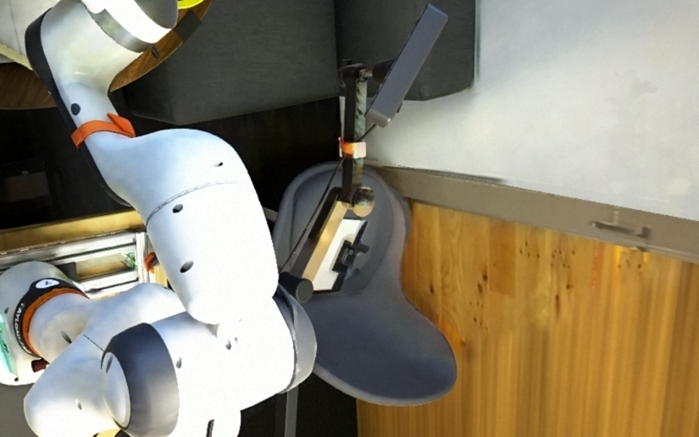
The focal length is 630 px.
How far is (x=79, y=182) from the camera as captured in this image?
199.7 cm

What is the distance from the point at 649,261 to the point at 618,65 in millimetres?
584

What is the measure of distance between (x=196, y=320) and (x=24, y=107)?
1.656 feet

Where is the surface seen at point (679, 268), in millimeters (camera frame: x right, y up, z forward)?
(952, -143, 1868)

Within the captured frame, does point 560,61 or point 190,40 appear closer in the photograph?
point 190,40

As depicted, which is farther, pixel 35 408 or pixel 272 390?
pixel 35 408

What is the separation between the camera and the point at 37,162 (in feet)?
5.832

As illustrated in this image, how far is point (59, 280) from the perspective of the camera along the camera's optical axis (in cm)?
103.9

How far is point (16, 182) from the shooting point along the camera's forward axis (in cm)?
174.8

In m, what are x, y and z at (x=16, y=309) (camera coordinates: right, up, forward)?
(-0.532, -0.146, 0.991)

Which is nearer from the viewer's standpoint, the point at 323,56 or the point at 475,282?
the point at 323,56

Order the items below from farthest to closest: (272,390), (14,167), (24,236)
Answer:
(14,167) > (24,236) > (272,390)

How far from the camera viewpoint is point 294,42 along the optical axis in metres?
2.023

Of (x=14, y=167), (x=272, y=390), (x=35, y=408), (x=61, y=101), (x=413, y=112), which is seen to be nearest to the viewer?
(x=272, y=390)

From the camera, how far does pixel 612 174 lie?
6.350 ft

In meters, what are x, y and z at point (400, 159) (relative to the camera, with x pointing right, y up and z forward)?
(0.202, 0.235, 2.543)

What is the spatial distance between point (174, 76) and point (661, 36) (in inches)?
52.50

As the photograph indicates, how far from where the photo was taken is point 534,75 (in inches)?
80.05

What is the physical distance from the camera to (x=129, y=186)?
0.594 m

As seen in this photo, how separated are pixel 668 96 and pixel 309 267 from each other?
133.4 centimetres

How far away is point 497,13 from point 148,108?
114.8cm

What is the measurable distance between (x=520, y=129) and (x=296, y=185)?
0.764 metres

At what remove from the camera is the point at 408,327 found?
2.359m
